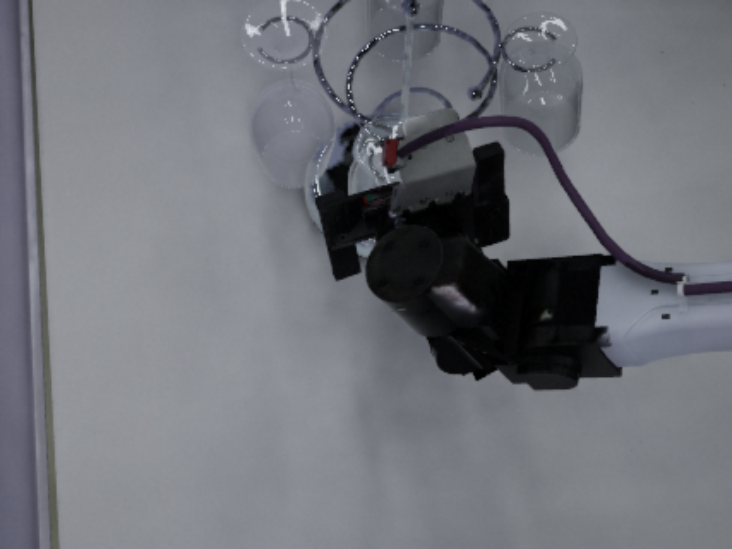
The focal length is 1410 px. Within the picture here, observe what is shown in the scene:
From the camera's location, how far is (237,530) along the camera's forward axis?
119.8 cm

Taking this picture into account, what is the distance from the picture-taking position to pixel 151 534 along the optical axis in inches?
47.12

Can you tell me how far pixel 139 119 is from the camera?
1.364 metres

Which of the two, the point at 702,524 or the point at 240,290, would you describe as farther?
the point at 240,290

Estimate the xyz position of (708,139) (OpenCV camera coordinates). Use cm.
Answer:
(33.0, -12.9, 135.7)

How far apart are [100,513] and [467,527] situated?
31.4 centimetres

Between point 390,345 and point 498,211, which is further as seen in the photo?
point 390,345

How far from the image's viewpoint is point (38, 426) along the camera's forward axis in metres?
1.244

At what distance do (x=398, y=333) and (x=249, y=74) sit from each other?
0.310 metres

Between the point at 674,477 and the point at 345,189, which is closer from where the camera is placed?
the point at 674,477

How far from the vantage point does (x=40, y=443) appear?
1.237 meters

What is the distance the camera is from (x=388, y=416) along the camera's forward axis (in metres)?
1.241

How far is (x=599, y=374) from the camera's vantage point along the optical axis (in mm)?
963

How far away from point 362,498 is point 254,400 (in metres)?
0.130

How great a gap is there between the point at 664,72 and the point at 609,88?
5.8 centimetres

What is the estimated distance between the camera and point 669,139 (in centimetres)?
135.7

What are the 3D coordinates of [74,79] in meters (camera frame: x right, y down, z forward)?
(-0.287, -0.192, 1.382)
